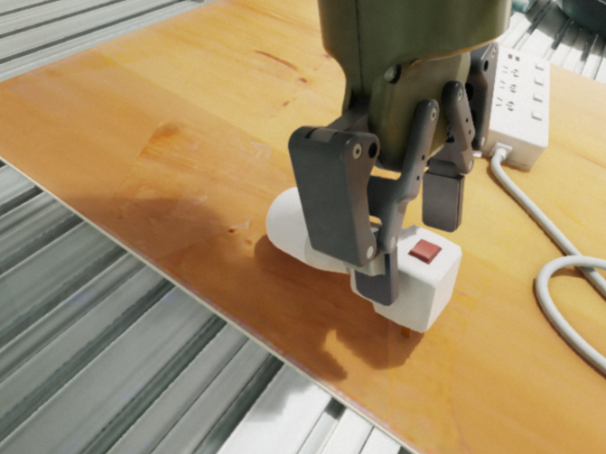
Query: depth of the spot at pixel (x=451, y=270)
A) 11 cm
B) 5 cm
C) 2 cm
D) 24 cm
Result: D)
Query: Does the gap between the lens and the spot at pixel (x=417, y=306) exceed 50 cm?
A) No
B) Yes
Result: A)
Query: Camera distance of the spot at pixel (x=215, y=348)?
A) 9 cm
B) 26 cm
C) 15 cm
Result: B)
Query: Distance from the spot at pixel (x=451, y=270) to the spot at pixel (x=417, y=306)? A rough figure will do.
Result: 3 cm
